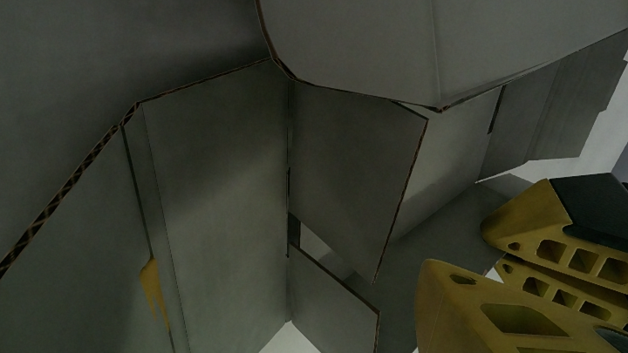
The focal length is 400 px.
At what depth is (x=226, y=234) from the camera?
0.10 metres

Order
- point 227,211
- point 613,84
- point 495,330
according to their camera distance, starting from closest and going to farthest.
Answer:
point 495,330 < point 227,211 < point 613,84

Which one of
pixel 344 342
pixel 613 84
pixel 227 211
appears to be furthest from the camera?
pixel 613 84

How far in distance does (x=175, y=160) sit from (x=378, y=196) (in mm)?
43

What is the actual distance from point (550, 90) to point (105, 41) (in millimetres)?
229

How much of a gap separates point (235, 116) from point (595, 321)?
0.07 meters

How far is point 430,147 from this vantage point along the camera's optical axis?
0.17 meters

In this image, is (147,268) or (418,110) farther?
(418,110)

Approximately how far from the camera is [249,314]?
0.12 metres

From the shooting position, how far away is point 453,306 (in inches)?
2.70

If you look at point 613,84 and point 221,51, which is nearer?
point 221,51

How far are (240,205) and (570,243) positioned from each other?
0.466 ft

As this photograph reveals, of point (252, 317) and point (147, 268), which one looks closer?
point (147, 268)

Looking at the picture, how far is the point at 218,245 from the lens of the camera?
96mm

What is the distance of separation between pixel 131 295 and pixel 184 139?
0.03 metres

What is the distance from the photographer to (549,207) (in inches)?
6.85

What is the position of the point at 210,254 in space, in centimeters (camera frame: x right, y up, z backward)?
(-2.5, -1.9, -9.5)

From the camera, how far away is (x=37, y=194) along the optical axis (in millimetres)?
82

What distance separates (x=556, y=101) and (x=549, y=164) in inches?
5.11

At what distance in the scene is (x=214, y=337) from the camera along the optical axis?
109 mm

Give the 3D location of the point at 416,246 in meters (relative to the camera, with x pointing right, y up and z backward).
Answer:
(0.047, -0.032, -0.184)

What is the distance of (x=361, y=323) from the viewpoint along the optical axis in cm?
10.7

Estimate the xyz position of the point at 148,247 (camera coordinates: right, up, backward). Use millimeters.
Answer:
(-33, -14, -78)
